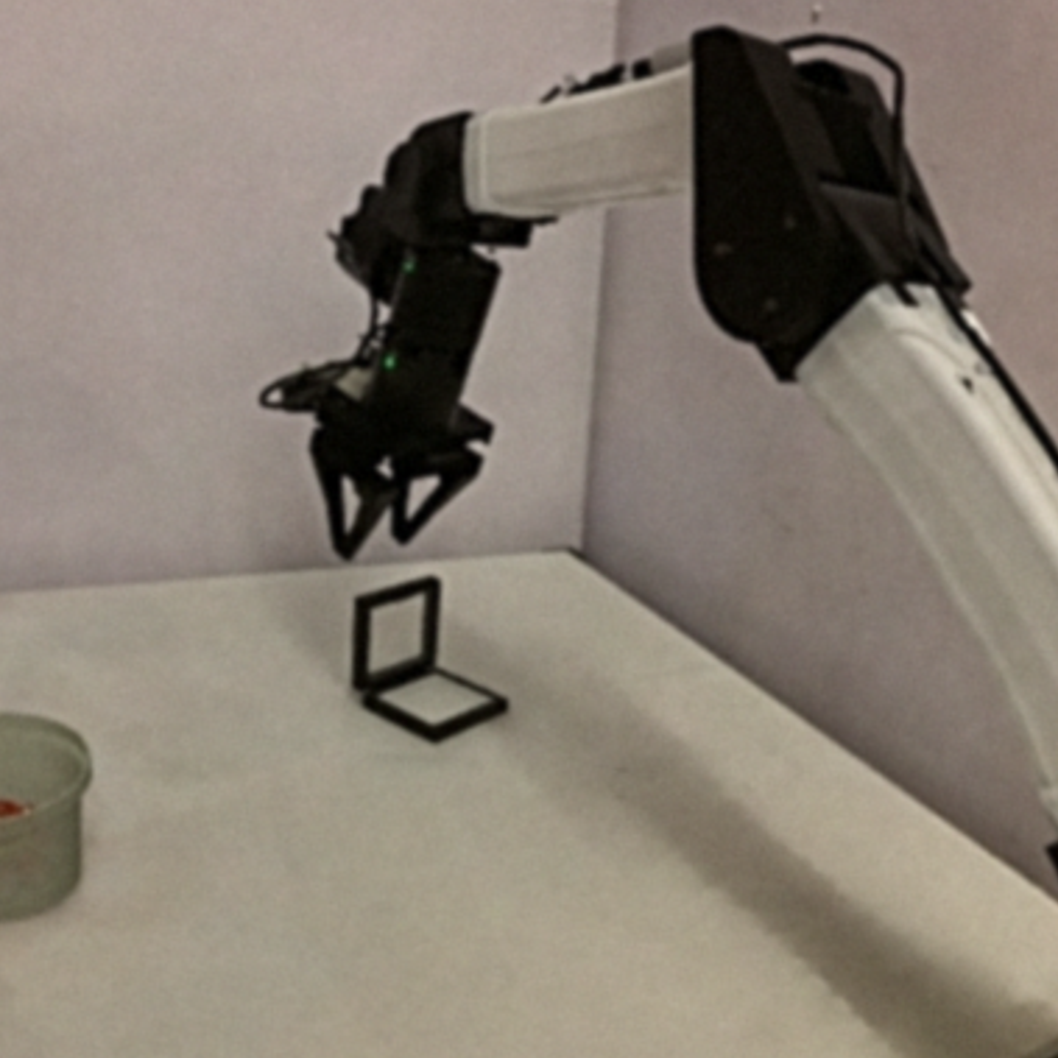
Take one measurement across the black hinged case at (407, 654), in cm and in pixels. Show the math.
Real size ≈ 10.6 cm
Endpoints: (373, 591), (453, 736)
Size in pixels = sqrt((453 - 373)^2 + (736 - 591)^2) = 166 px
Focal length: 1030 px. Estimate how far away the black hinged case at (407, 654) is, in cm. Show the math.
Distance = focal length * real size / size in pixels = 1030 * 10.6 / 166 = 65.8 cm
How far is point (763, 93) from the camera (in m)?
0.339
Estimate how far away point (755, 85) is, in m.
0.342
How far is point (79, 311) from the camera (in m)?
0.807
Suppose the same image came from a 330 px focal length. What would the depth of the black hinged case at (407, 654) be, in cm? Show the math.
Distance = focal length * real size / size in pixels = 330 * 10.6 / 166 = 21.1 cm
